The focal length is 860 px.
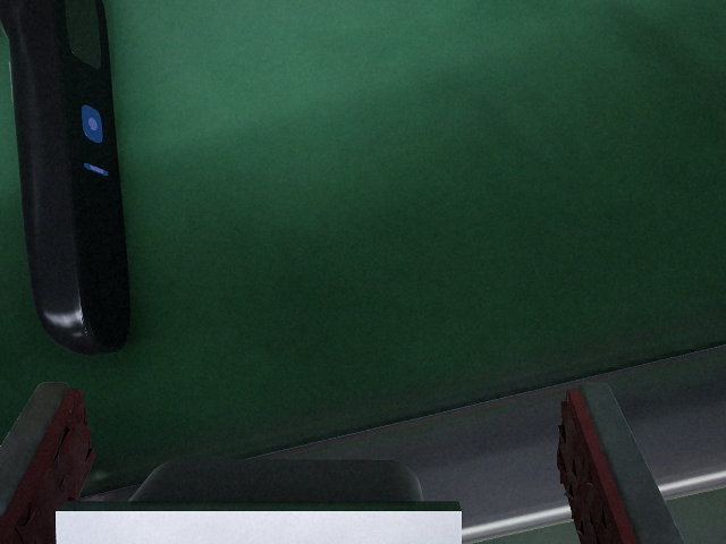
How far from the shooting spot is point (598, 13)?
0.300 meters

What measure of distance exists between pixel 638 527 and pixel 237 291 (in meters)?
0.202

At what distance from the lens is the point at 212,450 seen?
29.4 cm

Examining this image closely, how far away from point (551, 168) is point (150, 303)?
14.9 cm

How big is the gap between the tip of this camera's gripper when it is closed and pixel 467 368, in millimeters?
137

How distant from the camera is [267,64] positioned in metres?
0.315

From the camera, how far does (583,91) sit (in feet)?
0.970

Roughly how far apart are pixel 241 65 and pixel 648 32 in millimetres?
145

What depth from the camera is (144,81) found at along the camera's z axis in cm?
32.2

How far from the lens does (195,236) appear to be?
30.8cm

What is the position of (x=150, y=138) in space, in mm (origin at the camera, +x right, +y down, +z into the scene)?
(-79, -49, 317)

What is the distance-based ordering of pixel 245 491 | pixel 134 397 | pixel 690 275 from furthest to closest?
1. pixel 134 397
2. pixel 690 275
3. pixel 245 491

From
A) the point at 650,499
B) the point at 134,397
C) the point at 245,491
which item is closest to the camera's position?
the point at 245,491

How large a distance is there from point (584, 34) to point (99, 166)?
0.578 feet

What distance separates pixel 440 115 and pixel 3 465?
8.17 inches

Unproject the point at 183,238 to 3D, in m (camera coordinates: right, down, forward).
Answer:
(-0.065, -0.012, 0.309)

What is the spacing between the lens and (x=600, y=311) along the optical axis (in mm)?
282

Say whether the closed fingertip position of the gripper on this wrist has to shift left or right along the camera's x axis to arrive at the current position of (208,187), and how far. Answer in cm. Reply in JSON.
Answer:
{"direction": "left", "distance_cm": 4.9}

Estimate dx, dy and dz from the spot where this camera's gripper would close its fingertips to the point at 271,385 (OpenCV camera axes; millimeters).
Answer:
(-24, 12, 140)

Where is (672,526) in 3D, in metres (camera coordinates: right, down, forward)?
(0.043, 0.036, 0.120)

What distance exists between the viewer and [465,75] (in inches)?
11.93

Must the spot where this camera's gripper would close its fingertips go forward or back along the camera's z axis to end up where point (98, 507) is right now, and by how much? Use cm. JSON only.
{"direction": "back", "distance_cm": 9.7}

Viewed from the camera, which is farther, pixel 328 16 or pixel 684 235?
pixel 328 16

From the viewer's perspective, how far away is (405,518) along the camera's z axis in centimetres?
5.7

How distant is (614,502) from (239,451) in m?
0.187

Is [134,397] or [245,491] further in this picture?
[134,397]

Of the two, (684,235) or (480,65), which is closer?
(684,235)
